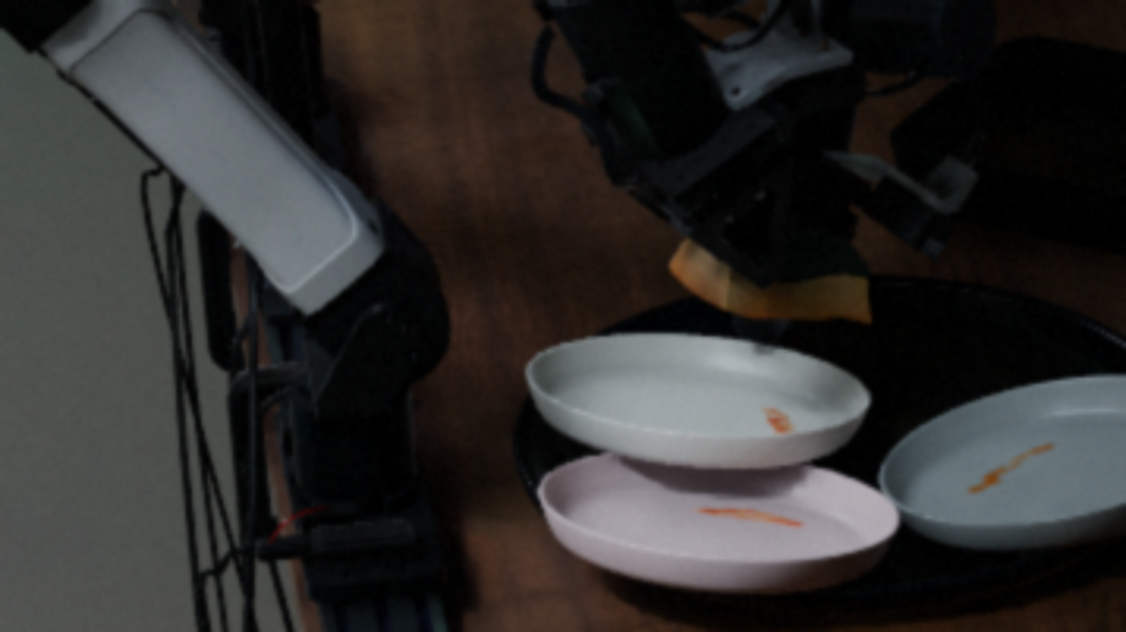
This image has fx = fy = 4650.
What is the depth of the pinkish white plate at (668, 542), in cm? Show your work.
True span ≈ 18.5 cm
Edge pixels: (547, 517), (892, 534)
Span in the image = √((892 − 547)² + (534 − 517)²) = 345 px
Depth = focal length × true span / span in the image = 4650 × 18.5 / 345 = 249.3 cm
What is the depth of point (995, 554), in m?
2.380
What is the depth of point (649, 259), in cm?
270.7
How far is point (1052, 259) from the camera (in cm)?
269.1
